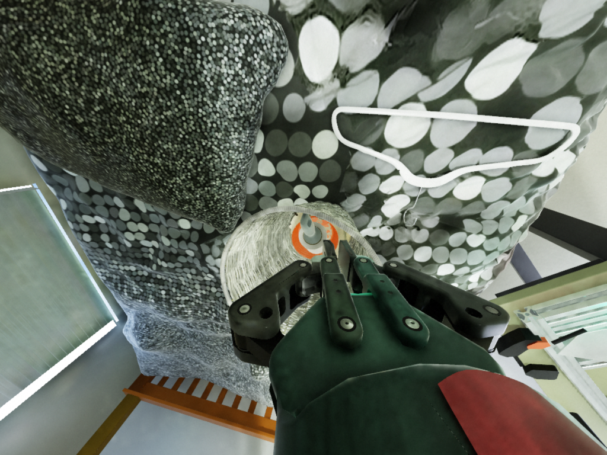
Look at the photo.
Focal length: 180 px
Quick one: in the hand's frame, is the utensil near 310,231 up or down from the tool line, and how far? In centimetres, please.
Shift 3.2 cm down.
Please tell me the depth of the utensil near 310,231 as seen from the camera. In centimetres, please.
Looks like 30.7 cm.
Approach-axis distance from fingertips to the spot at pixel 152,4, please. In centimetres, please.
Estimated 20.8 cm.
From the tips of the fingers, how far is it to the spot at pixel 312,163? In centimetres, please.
Looks like 31.7 cm.
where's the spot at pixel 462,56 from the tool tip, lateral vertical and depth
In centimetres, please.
24.0 cm right, 24.9 cm up and 22.3 cm forward.
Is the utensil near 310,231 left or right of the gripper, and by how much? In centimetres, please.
1.5 cm left, roughly.
